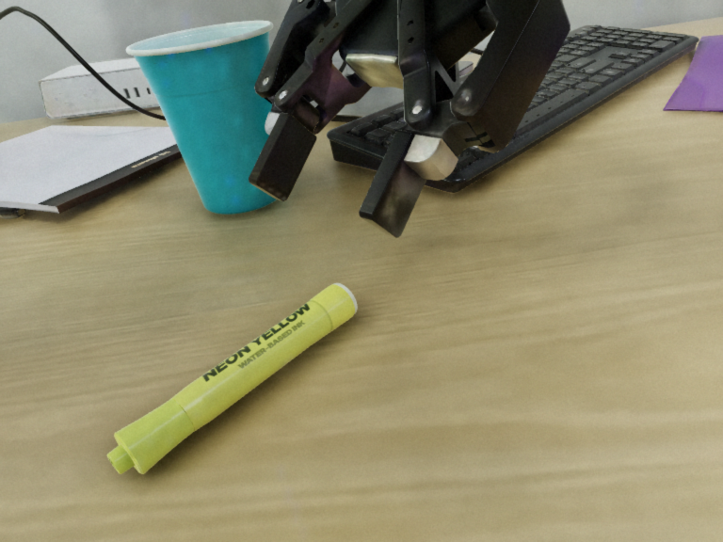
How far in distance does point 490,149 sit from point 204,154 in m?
0.220

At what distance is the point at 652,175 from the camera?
34.3cm

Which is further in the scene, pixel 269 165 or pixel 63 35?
pixel 63 35

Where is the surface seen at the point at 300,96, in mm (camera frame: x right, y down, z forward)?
(-28, -82, 242)

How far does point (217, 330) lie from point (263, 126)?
0.521 ft

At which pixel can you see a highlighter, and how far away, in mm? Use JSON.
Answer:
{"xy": [329, 310], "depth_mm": 238}

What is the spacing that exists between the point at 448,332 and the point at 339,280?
2.96 inches

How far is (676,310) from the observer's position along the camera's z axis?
0.230 meters

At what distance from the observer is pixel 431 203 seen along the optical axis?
352mm

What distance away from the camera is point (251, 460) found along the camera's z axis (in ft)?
0.630

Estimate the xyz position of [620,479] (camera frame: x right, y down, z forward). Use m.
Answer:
(0.084, 0.067, 0.166)

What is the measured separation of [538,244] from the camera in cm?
29.1

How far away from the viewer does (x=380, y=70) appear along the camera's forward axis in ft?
0.742

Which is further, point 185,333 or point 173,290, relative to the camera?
point 173,290

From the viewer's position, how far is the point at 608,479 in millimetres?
167

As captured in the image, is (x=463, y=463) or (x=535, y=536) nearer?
(x=535, y=536)

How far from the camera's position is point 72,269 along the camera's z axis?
0.341 m

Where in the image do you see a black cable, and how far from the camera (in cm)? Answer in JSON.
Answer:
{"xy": [134, 106], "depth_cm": 56.1}

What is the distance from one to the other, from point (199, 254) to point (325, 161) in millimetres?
160
